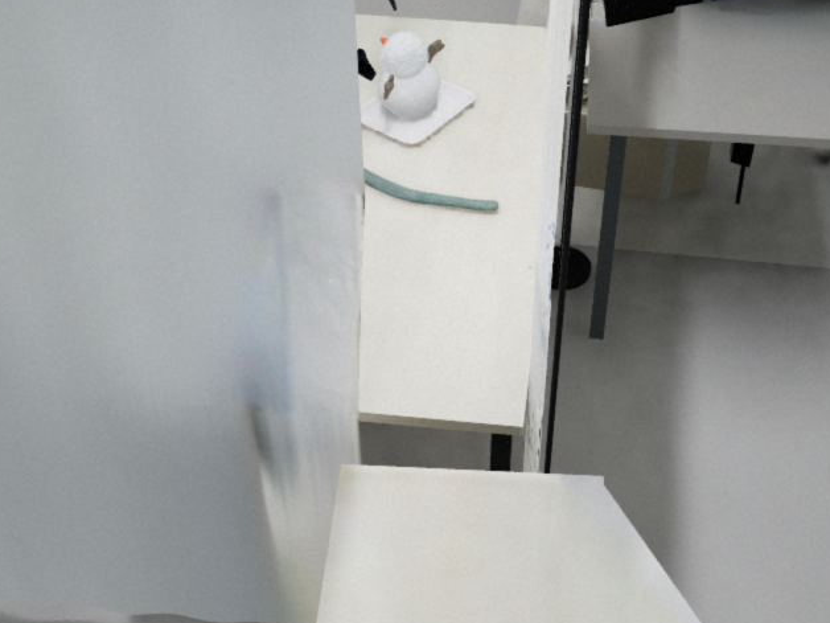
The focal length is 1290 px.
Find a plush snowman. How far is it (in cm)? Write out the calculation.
Position in the image: (406, 94)
Edge pixels: (406, 118), (413, 33)
Apparent span = sqrt((413 - 406)^2 + (118 - 33)^2) = 85 px
True span: about 19.8 cm
Depth = focal length * true span / apparent span = 1290 * 19.8 / 85 = 300.5 cm
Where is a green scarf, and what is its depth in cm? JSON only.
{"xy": [414, 196], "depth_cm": 282.2}
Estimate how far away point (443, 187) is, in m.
2.876
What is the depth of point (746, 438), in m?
3.348
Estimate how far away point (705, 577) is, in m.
3.036
